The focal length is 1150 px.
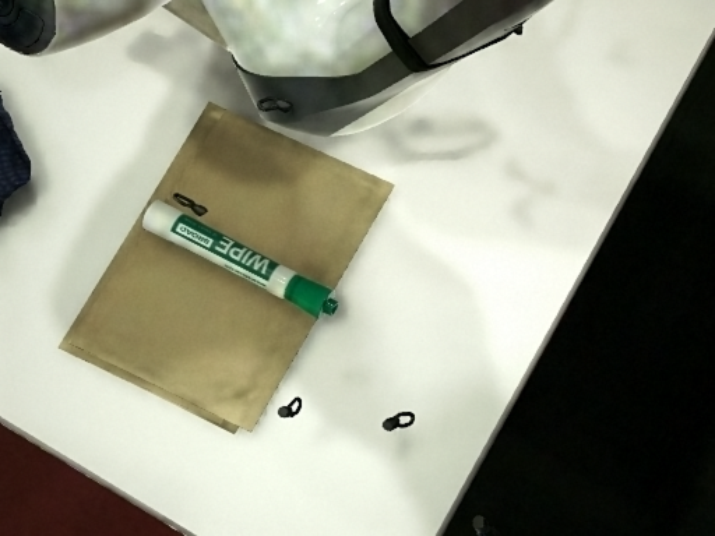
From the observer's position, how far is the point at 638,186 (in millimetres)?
1461

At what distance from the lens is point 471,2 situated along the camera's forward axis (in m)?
0.315

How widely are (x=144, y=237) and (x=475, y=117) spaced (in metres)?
0.206

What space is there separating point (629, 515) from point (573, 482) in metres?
0.071

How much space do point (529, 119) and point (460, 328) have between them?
0.139 m

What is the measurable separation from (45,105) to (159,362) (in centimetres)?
18.6

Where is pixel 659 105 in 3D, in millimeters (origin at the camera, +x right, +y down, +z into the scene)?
(179, -96, 683)

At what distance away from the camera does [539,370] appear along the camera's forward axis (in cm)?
137.3

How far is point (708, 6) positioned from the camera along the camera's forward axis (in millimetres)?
708

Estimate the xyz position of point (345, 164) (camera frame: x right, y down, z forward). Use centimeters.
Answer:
(-0.7, -6.1, 67.3)

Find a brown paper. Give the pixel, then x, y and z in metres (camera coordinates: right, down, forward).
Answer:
(196, 134), at (-0.096, -0.079, 0.687)

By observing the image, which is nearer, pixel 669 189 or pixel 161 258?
pixel 161 258

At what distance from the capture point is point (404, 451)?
609 mm

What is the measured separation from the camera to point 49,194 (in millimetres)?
678

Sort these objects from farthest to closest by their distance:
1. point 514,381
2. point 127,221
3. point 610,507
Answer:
point 610,507 → point 127,221 → point 514,381

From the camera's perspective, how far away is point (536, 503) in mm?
1312

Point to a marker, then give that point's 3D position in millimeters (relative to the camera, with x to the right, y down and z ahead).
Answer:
[253, 270], at (-57, 1, 631)

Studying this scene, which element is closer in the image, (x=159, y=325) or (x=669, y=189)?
(x=159, y=325)

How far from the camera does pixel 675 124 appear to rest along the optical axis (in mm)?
1493
